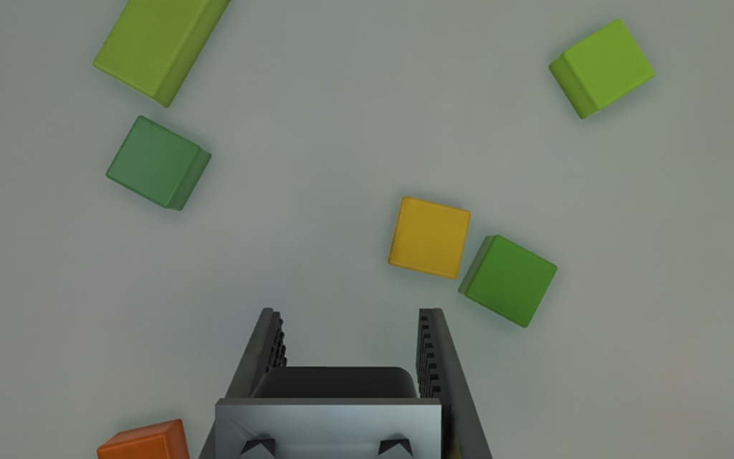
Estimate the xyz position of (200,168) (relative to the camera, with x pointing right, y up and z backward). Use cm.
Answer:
(-7.1, 2.6, -19.5)

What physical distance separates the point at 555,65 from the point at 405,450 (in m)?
0.191

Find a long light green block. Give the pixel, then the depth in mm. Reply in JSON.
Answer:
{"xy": [135, 51], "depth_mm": 186}

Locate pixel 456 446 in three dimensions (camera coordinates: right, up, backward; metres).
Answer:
(0.020, -0.049, -0.103)

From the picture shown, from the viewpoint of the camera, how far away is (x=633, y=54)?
0.189 meters

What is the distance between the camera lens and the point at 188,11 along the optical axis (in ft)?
0.613

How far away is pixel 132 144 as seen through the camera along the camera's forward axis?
184 mm

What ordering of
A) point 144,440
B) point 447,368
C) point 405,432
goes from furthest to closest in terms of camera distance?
1. point 144,440
2. point 447,368
3. point 405,432

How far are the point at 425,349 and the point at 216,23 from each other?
16.6 centimetres

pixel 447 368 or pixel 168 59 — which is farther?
pixel 168 59

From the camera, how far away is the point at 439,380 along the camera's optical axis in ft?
0.384

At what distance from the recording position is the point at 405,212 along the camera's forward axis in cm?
18.5

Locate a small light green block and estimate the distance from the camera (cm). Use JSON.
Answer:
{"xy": [584, 67], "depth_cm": 18.8}

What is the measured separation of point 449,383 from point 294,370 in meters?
0.059

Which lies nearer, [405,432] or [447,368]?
[405,432]

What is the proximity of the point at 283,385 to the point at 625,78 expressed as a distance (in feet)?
0.627

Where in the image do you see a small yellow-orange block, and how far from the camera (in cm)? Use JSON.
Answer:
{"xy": [430, 242], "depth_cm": 18.5}

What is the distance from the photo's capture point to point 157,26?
186mm

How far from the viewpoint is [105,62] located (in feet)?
0.609

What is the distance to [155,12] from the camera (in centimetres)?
18.7
